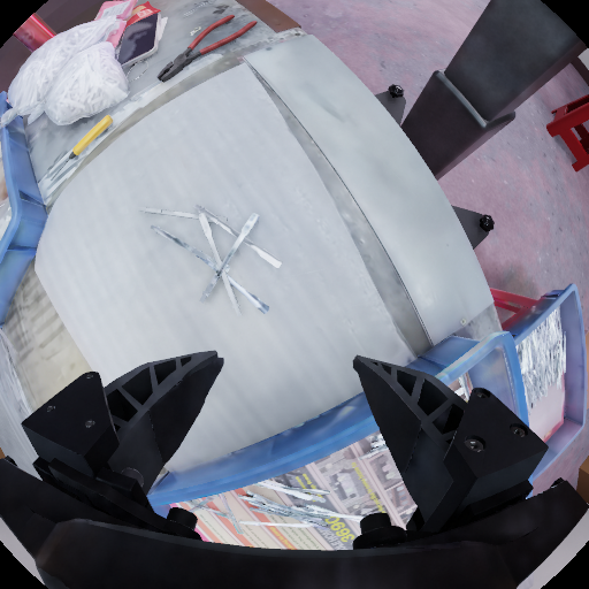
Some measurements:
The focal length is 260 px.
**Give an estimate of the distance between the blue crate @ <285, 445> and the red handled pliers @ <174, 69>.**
Around 448 mm.

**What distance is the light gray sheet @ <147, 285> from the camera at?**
Around 240 mm.

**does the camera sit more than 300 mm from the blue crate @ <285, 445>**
No.

